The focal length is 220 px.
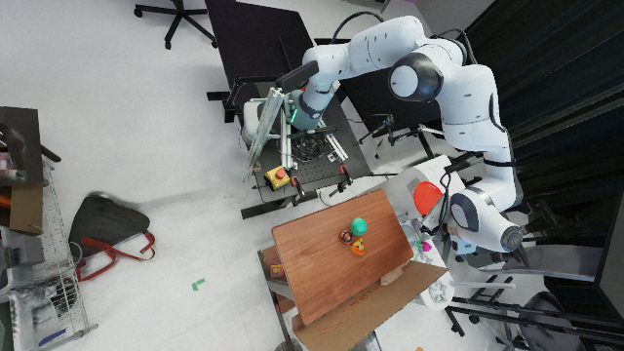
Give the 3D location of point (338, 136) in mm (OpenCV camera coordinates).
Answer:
(145, -214, 1167)

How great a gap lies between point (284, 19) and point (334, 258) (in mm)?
1448

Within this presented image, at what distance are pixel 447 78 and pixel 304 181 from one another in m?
0.65

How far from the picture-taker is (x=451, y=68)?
48.0cm

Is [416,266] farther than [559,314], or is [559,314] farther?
[559,314]

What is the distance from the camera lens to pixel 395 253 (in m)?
0.97

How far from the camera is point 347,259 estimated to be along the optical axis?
34.41 inches

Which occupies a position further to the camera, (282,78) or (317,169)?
(317,169)

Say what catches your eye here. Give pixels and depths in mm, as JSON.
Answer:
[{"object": "rucksack", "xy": [95, 222], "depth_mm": 1154}, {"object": "yellow stop button box", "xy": [273, 175], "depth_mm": 875}]

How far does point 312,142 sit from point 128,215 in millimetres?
1125

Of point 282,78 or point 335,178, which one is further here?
point 335,178

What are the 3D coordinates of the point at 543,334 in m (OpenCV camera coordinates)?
(1.587, 1.092, 1.475)

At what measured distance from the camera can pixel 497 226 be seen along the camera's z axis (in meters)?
0.54

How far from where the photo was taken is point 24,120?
39.57 inches

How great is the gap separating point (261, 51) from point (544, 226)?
2433mm

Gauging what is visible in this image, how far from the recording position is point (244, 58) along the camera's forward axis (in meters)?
1.13

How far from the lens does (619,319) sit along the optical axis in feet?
3.11

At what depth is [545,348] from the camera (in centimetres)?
143.5
